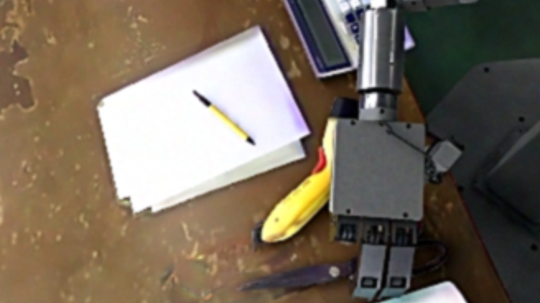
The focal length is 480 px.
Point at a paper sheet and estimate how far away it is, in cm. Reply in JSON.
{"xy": [162, 121], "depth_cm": 77.3}
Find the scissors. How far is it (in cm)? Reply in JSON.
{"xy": [318, 275], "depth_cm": 65.3}
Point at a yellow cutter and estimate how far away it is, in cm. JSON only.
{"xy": [303, 200], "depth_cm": 65.1}
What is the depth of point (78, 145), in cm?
79.2
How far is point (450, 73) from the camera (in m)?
1.61
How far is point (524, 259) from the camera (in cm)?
102.8
